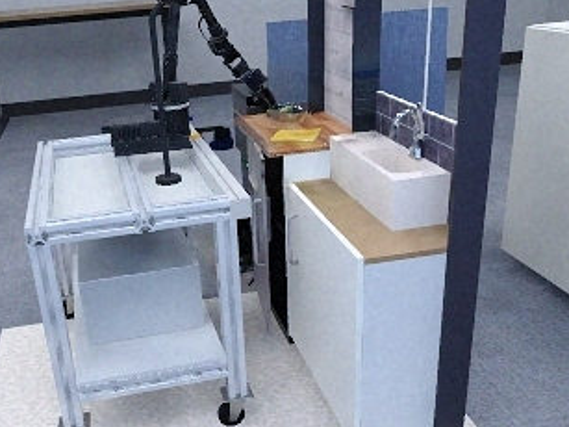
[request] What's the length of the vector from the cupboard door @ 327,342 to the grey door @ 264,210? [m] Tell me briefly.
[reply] I get 0.37 m.
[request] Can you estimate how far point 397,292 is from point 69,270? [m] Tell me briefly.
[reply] Around 1.02 m, point to point.
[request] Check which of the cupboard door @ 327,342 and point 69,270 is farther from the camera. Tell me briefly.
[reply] I think point 69,270.
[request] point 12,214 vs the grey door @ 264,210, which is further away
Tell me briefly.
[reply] Point 12,214, it's more distant.
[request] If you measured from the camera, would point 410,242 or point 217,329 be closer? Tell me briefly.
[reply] I'd say point 410,242.
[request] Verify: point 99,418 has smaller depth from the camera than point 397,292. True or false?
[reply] False
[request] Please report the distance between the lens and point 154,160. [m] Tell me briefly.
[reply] Point 154,160 sits about 1.65 m away.
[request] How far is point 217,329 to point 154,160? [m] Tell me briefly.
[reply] 0.51 m or so.
